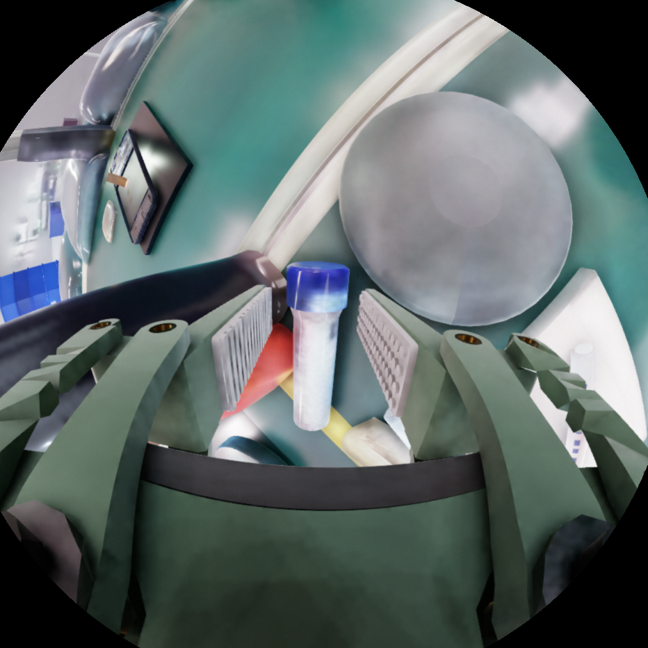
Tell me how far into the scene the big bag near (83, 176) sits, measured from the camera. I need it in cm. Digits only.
22.0

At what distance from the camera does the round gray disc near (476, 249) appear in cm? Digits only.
9.0

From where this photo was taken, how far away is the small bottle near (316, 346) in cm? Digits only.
13.6

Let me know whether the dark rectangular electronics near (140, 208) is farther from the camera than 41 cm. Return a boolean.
False

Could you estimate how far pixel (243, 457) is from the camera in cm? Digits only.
22.0

